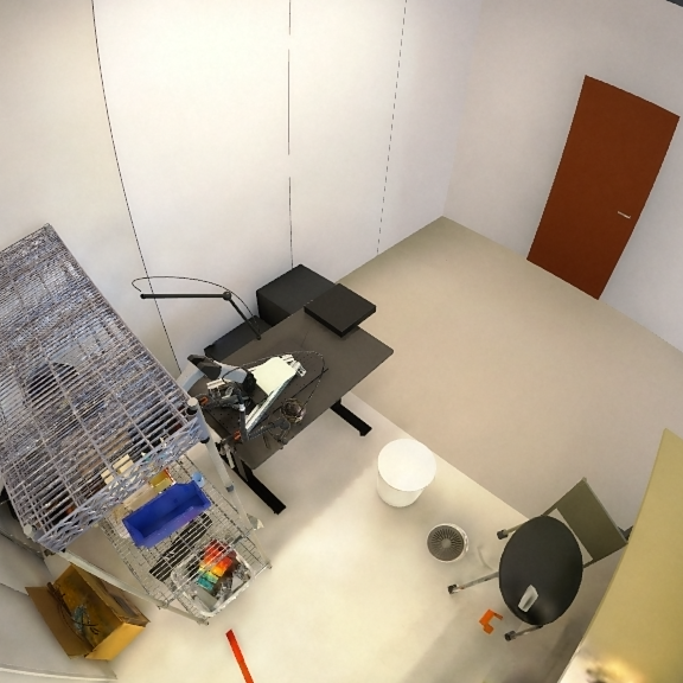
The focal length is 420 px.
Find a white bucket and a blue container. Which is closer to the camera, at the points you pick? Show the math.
White bucket: at (395, 466), depth ≈ 225.6 cm
Blue container: at (148, 522), depth ≈ 151.6 cm
Comparison: 151.6 < 225.6
Answer: blue container
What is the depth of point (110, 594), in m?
1.632
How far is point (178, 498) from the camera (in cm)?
159.3
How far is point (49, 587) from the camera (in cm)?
149.2
